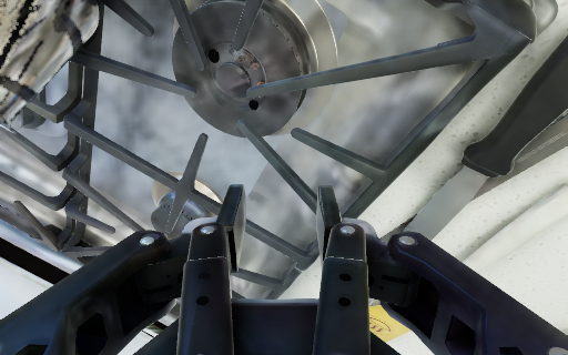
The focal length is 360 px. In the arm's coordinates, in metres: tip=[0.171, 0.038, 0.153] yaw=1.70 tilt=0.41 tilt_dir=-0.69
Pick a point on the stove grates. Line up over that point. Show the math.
Stove grates: at (501, 39)
Where the gripper would land: (346, 63)
Error right in the picture: about 0.090 m
Error up in the picture: about 0.052 m
Picture right, in the arm's axes = (cos(yaw), sin(yaw)) = (cos(1.70), sin(1.70)) = (-0.129, 0.992)
Picture up, in the arm's axes = (-sin(yaw), cos(yaw)) = (-0.992, -0.129)
Move = error right * picture right + error up * picture up = 0.090 * (-0.129, 0.992) + 0.052 * (-0.992, -0.129) = (-0.063, 0.083) m
Target = tip + move = (0.171, 0.038) + (-0.063, 0.083) = (0.108, 0.121) m
Distance to move = sqrt((-0.063)^2 + 0.083^2) = 0.104 m
Lined up before moving (within 0.02 m)? 0.104 >= 0.02, so no
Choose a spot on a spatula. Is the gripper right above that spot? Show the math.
Spatula: at (558, 203)
Where the gripper would land: (346, 63)
Error right in the picture: about 0.178 m
Error up in the picture: about -0.073 m
Picture right, in the arm's axes = (cos(yaw), sin(yaw)) = (cos(1.70), sin(1.70)) = (-0.129, 0.992)
Picture up, in the arm's axes = (-sin(yaw), cos(yaw)) = (-0.992, -0.129)
Move = error right * picture right + error up * picture up = 0.178 * (-0.129, 0.992) + (-0.073) * (-0.992, -0.129) = (0.049, 0.186) m
Target = tip + move = (0.171, 0.038) + (0.049, 0.186) = (0.220, 0.224) m
Distance to move = sqrt(0.049^2 + 0.186^2) = 0.192 m
Lined up (within 0.02 m)? 0.192 >= 0.02, so no
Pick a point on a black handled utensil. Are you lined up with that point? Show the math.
Black handled utensil: at (503, 151)
Where the gripper would land: (346, 63)
Error right in the picture: about 0.123 m
Error up in the picture: about -0.030 m
Picture right, in the arm's axes = (cos(yaw), sin(yaw)) = (cos(1.70), sin(1.70)) = (-0.129, 0.992)
Picture up, in the arm's axes = (-sin(yaw), cos(yaw)) = (-0.992, -0.129)
Move = error right * picture right + error up * picture up = 0.123 * (-0.129, 0.992) + (-0.030) * (-0.992, -0.129) = (0.014, 0.126) m
Target = tip + move = (0.171, 0.038) + (0.014, 0.126) = (0.185, 0.164) m
Distance to move = sqrt(0.014^2 + 0.126^2) = 0.127 m
Lined up (within 0.02 m)? 0.127 >= 0.02, so no
